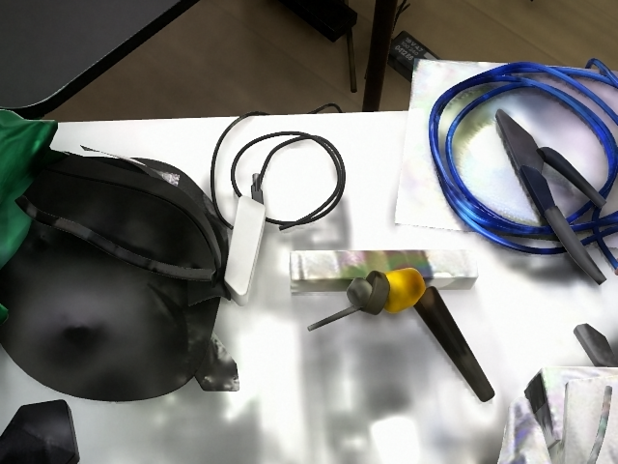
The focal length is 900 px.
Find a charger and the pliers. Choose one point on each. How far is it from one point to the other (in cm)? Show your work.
Charger: pixel (235, 279), depth ≈ 77.5 cm
Pliers: pixel (529, 173), depth ≈ 85.0 cm
Offset across the image ≈ 28.8 cm
Depth offset = 85.0 - 77.5 = 7.5 cm
Distance = sqrt(offset across the image^2 + depth offset^2) = sqrt(28.8^2 + 7.5^2) = 29.8 cm
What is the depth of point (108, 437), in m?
0.734
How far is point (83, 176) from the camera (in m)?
0.767
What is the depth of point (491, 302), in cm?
80.9
